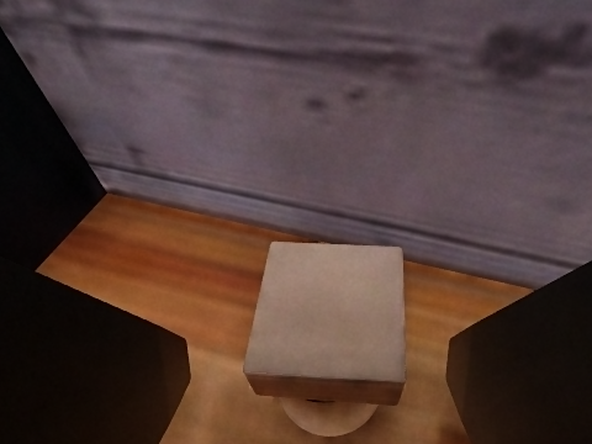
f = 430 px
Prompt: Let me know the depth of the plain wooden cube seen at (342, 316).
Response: approximately 7.9cm

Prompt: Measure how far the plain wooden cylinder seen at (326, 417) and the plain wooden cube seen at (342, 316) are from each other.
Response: approximately 2.8cm

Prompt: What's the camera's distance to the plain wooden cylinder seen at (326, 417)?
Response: approximately 9.2cm

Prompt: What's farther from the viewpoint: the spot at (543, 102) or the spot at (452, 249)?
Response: the spot at (452, 249)

